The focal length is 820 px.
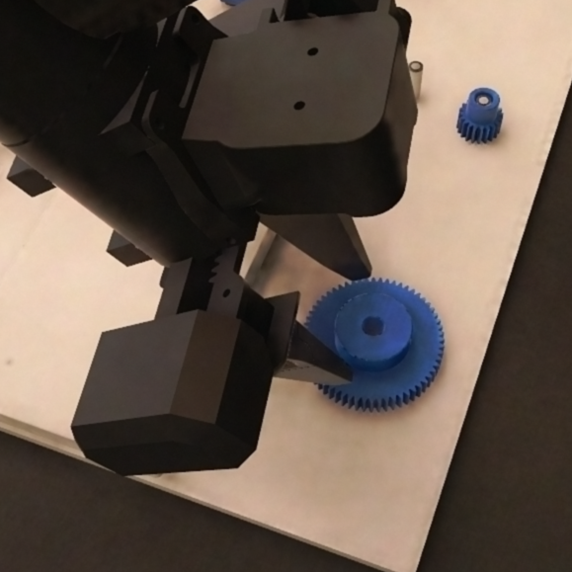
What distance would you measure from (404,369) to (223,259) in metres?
0.12

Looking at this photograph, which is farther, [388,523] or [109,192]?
[388,523]

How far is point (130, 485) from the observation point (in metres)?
0.34

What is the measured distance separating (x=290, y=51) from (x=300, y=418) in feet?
0.54

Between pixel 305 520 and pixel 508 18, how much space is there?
30.5 centimetres

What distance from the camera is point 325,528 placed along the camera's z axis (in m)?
0.32

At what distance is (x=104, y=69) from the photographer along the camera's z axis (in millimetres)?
223

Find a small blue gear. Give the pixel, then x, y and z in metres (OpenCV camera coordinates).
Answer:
(487, 126), at (0.100, -0.078, 0.415)

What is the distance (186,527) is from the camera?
333 mm

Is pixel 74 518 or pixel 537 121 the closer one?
pixel 74 518

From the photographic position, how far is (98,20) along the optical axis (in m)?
0.19

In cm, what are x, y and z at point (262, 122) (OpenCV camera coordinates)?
(-0.6, -4.4, 22.5)

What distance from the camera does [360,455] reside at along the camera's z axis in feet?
1.11

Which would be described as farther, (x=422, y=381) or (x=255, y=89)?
(x=422, y=381)

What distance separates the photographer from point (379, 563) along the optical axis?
0.31 meters

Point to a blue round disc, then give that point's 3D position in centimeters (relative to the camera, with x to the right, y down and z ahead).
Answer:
[390,314], at (4.5, 1.3, 35.0)

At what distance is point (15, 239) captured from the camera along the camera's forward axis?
409 mm

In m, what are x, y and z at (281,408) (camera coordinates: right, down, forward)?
(-0.002, 0.053, 0.352)

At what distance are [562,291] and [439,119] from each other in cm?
11.4
